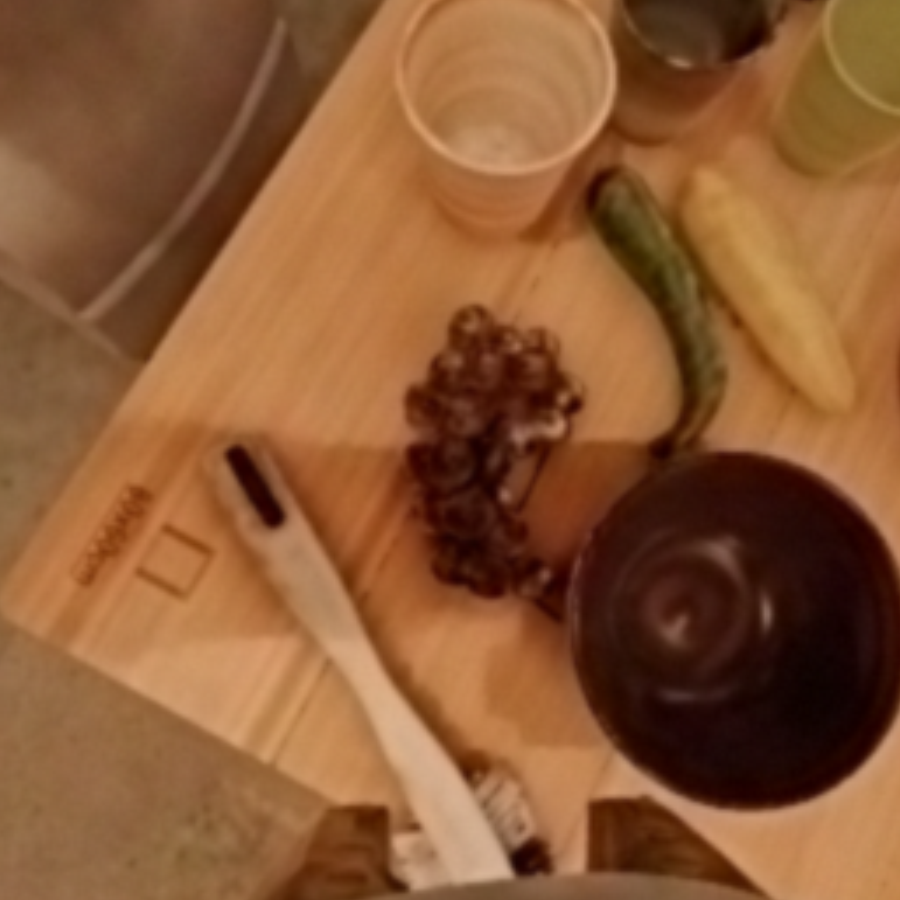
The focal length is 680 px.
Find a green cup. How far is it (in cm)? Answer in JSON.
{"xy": [898, 15], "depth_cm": 34.1}
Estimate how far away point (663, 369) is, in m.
0.37
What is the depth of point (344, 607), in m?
0.32
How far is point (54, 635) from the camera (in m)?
0.33
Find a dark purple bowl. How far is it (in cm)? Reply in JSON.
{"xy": [772, 646], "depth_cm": 33.9}
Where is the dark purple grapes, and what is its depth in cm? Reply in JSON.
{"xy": [474, 457], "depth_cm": 33.5}
